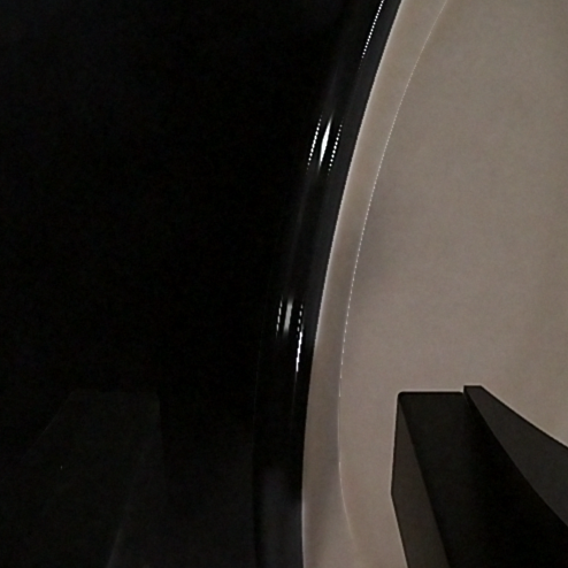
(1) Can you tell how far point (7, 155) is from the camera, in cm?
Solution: I'd estimate 12.0 cm.
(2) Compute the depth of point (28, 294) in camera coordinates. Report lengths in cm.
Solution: Roughly 12.8 cm from the viewpoint.
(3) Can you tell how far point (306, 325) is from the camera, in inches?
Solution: Roughly 3.8 in.
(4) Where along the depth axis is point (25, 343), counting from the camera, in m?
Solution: 0.129 m from the camera.
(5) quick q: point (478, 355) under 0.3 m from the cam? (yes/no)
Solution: yes
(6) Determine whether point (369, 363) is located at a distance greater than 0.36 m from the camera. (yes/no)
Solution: no
